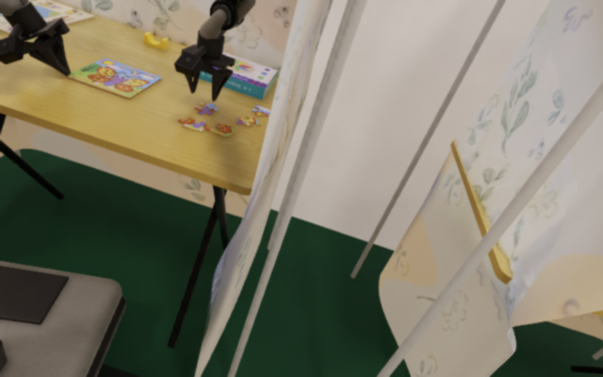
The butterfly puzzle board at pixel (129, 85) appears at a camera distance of 35.0 inches.
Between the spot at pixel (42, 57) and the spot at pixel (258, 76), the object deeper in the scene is the spot at pixel (258, 76).
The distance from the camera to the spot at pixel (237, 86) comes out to 40.3 inches.
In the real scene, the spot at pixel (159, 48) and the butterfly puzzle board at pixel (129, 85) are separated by 11.1 inches, point to point.
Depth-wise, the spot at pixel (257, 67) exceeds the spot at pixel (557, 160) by 24.1 inches.
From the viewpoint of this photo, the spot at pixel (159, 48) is 43.9 inches away.
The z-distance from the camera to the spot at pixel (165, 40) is 43.7 inches.
